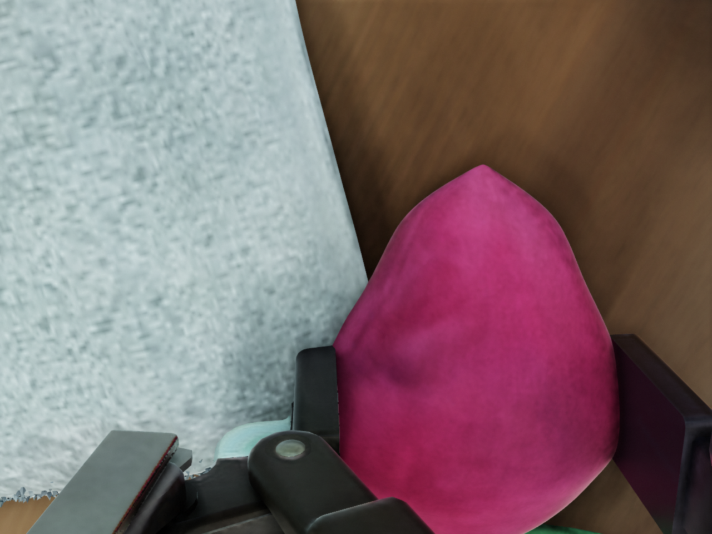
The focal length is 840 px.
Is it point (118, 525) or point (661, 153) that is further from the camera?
point (661, 153)

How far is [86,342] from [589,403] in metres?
0.090

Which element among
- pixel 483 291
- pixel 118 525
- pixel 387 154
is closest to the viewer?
pixel 118 525

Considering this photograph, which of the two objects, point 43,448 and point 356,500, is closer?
point 356,500

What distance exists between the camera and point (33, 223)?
143 mm

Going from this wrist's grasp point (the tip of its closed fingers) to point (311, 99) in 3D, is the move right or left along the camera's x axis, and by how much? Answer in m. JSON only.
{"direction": "left", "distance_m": 0.029}

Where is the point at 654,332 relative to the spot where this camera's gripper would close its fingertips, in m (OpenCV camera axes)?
(0.045, -0.007, 0.017)

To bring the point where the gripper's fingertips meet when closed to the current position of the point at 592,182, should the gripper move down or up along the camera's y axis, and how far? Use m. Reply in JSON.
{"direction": "up", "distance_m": 0.040}

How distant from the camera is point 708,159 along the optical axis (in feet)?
0.572

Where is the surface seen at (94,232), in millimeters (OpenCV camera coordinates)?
(-44, -6, 142)

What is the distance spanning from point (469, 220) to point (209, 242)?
0.148ft

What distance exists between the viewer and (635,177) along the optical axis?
0.573 ft

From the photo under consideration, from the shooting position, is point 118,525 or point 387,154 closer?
point 118,525

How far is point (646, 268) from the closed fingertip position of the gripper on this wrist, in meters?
0.049

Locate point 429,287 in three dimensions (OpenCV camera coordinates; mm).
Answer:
(13, 3, 142)

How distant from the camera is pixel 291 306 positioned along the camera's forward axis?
0.500 feet

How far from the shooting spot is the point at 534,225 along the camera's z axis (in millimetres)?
145

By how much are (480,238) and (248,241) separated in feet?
0.132

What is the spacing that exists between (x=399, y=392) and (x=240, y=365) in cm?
3.0

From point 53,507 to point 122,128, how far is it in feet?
0.216

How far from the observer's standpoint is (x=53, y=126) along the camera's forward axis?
0.137 metres

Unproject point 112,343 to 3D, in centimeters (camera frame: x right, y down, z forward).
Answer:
(-4.3, 1.4, 14.8)

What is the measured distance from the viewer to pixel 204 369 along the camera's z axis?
15.2cm

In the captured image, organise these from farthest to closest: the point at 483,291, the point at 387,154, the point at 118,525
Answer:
the point at 387,154 → the point at 483,291 → the point at 118,525

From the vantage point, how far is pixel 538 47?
0.541ft

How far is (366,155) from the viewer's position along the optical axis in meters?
0.170
